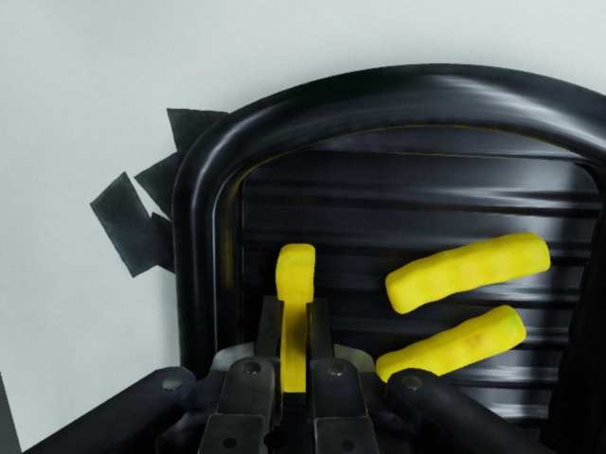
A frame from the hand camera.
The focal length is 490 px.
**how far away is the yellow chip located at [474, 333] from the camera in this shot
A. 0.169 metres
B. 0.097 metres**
A

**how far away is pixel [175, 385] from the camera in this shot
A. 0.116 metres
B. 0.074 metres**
A

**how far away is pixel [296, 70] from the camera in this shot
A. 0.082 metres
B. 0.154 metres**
B

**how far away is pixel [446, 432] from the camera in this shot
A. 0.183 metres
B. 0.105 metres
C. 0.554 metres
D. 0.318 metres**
B

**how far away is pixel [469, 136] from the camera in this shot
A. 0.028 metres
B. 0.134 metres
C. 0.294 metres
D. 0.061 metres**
B

